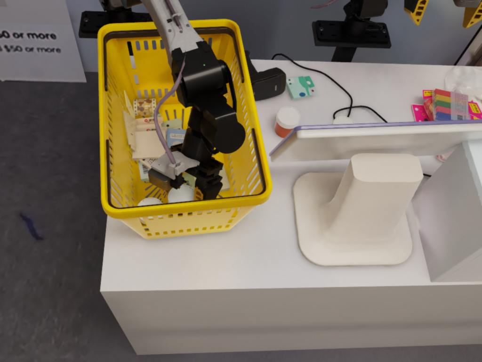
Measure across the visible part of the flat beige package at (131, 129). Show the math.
Actual size ≈ 13.0 cm
Edge pixels: (125, 92), (136, 151)
Apparent size = √((136 - 125)² + (151 - 92)²) = 60 px
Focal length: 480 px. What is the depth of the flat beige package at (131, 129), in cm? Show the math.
Distance = focal length × actual size / apparent size = 480 × 13.0 / 60 = 104.0 cm
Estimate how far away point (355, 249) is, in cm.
99.3
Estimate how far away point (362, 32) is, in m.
1.277
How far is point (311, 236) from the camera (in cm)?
100.0
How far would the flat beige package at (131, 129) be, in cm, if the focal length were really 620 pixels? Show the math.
Distance = focal length × actual size / apparent size = 620 × 13.0 / 60 = 134.3 cm
